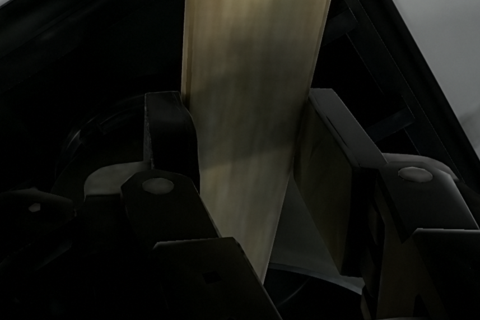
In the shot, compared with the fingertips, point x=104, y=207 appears lower.
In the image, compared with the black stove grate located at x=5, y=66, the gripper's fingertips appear lower.
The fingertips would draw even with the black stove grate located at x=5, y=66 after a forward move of 180mm.
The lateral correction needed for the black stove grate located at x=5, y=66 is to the left.
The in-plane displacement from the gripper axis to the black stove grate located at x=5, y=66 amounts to 67mm to the left and 53mm down.
